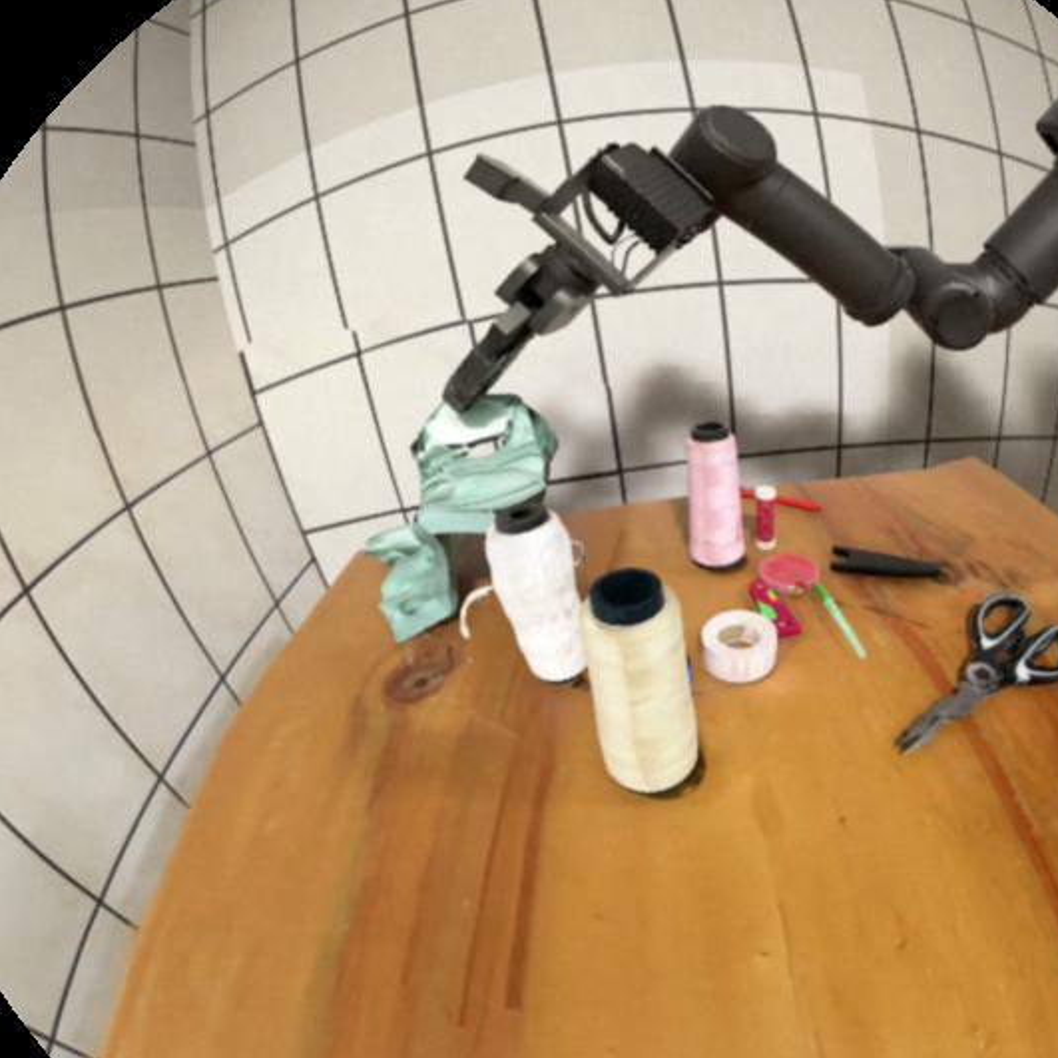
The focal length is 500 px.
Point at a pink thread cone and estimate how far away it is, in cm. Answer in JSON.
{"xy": [720, 455], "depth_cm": 39.1}
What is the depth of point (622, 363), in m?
0.796
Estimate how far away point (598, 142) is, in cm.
57.8
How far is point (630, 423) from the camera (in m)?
0.856
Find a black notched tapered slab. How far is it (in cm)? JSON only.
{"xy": [875, 560], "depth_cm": 40.7}
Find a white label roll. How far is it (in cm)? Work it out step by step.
Location: (714, 642)
Edge pixels: (701, 645), (777, 645)
Apparent size = 777 - 701 = 76 px
Actual size ~ 5.2 cm
Distance from the camera = focal length * actual size / apparent size = 500 * 5.2 / 76 = 34.2 cm
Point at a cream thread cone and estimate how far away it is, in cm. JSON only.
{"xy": [652, 640], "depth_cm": 21.1}
